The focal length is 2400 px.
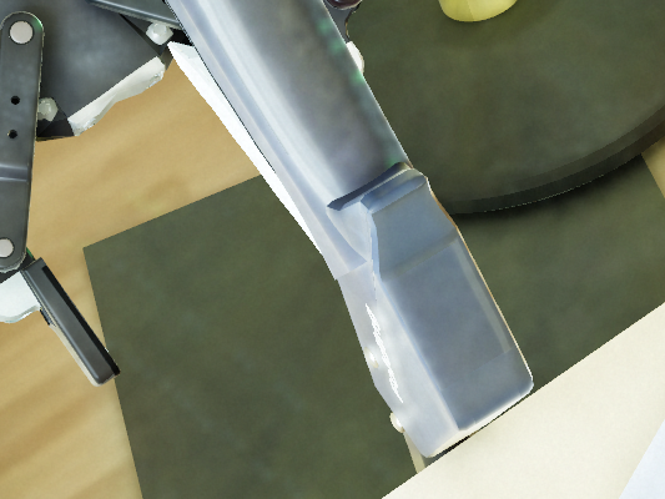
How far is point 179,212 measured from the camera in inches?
69.38

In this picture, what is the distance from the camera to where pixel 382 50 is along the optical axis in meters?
1.75

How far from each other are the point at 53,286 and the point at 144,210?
1.15m

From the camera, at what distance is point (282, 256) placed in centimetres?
169.6

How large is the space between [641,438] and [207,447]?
1095 mm

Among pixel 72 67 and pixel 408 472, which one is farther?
pixel 408 472

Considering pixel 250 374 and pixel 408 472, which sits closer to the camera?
pixel 408 472

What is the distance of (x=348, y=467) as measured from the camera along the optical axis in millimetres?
1540

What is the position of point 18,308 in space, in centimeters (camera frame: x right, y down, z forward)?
(-8.4, 1.6, 63.8)

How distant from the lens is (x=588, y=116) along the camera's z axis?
1.65 m

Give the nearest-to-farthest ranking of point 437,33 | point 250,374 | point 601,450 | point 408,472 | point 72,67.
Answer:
point 601,450 < point 72,67 < point 408,472 < point 250,374 < point 437,33

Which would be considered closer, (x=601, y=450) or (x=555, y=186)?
(x=601, y=450)

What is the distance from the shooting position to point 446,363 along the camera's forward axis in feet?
1.47

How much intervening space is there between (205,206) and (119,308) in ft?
0.35

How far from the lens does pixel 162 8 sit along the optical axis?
0.64 m

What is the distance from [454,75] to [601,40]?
4.20 inches

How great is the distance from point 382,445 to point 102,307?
275 millimetres

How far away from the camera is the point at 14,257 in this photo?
2.079ft

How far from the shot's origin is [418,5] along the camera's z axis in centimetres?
175.8

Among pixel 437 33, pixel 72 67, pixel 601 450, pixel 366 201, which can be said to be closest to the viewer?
pixel 366 201

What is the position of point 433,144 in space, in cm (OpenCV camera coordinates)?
(7.1, -7.4, 167.9)

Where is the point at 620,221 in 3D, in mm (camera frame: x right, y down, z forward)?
(194, -19, 1617)

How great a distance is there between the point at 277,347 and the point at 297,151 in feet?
3.89
